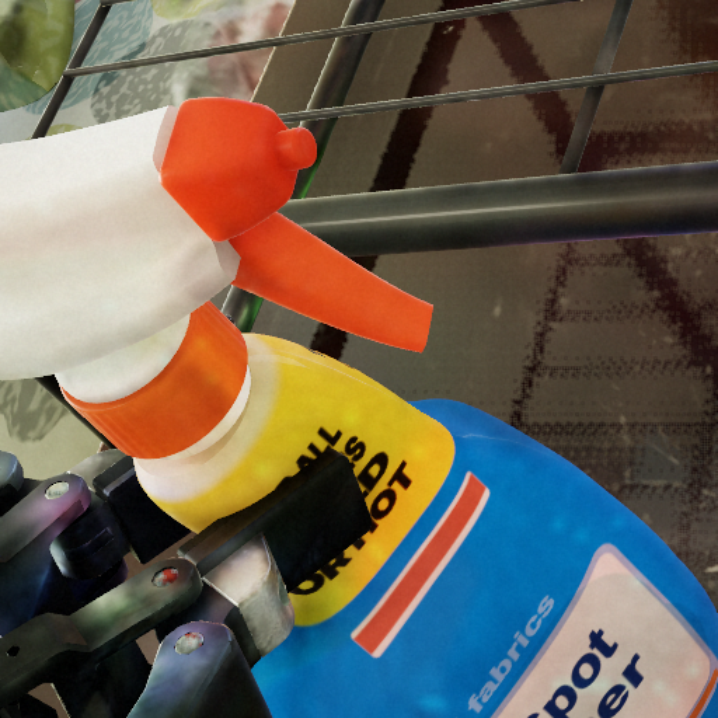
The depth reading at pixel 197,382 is 322 mm.
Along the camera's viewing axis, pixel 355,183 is 673 mm out.
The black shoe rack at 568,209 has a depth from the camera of 389 mm.
